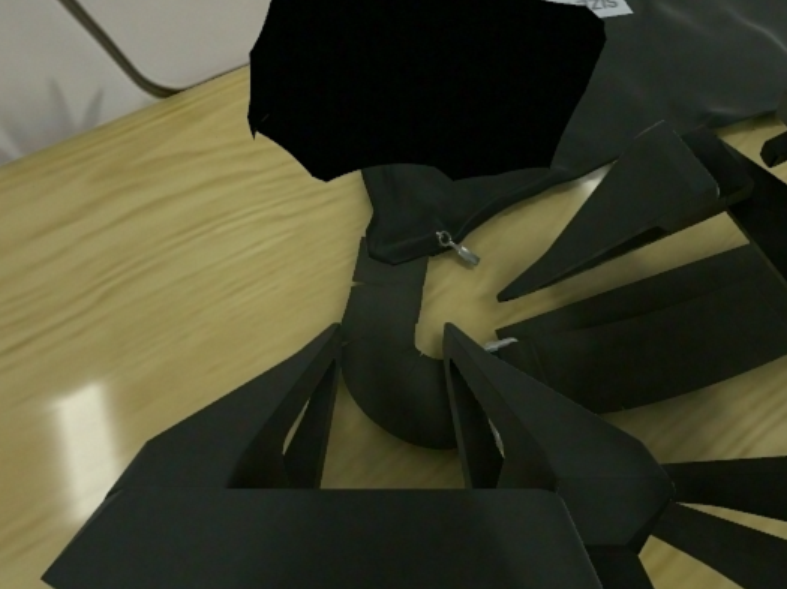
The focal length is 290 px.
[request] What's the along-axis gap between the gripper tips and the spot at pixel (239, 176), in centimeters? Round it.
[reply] approximately 9 centimeters
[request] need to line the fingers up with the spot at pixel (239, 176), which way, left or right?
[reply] left
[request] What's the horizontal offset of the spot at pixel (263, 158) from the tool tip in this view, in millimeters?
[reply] left: 83 millimeters
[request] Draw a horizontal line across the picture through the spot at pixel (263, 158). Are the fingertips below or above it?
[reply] below
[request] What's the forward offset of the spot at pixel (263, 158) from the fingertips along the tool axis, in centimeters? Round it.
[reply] approximately 10 centimeters
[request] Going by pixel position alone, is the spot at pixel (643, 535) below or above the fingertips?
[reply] below
